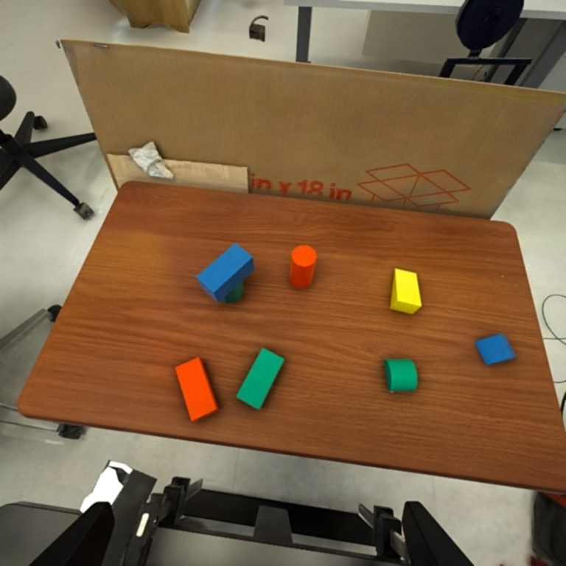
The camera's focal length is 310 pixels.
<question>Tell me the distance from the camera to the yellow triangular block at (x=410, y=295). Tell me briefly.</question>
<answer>I'd say 15.1in.</answer>
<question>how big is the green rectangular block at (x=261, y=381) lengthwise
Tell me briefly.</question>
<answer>Around 2.4in, longest side.</answer>
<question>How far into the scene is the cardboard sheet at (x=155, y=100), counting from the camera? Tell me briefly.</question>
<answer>16.3in, roughly.</answer>
